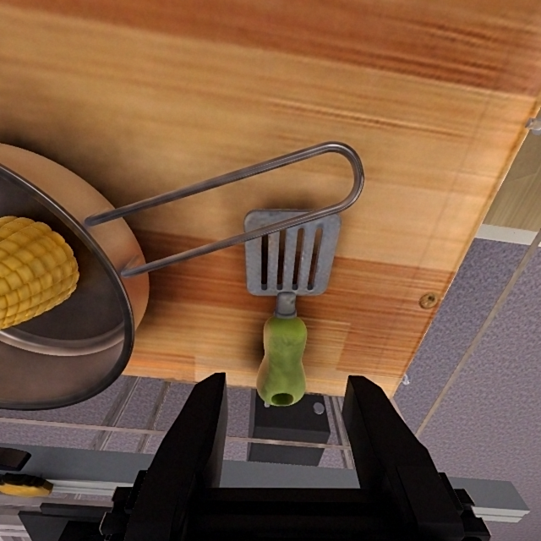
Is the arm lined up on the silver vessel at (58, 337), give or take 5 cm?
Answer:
Nope
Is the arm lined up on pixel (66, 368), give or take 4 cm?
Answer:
Nope
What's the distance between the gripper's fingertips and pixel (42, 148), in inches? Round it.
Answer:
5 in
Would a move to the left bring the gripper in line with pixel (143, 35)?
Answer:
Yep
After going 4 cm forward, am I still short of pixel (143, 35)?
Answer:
Nope
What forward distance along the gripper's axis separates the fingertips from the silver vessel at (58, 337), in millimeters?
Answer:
18 mm
